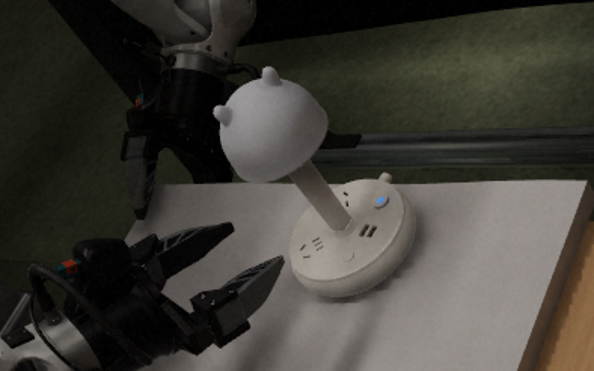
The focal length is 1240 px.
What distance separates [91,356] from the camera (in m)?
0.942

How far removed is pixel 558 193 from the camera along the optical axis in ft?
3.383

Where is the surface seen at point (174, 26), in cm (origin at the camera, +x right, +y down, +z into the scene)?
(-13.2, -17.1, 134.0)

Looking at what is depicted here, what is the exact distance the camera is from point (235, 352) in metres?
1.101

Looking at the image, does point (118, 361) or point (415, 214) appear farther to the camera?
point (415, 214)

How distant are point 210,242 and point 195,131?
0.261m

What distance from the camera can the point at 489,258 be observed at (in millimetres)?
1022

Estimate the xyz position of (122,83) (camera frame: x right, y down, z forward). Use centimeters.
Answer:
(-31.4, -18.3, 223.8)

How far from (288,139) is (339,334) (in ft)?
0.598

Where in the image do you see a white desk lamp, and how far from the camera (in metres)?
(324,242), 1.093 metres

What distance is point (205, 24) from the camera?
4.434 ft

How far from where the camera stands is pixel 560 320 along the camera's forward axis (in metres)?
0.972

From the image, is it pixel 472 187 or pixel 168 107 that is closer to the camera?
pixel 472 187

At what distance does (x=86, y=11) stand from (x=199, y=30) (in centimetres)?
80.9

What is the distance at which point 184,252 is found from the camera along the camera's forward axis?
3.474 feet

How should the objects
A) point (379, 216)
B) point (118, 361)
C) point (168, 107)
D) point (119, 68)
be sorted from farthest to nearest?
1. point (119, 68)
2. point (168, 107)
3. point (379, 216)
4. point (118, 361)

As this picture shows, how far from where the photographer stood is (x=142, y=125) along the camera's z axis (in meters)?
1.277

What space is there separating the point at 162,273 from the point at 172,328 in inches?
3.56
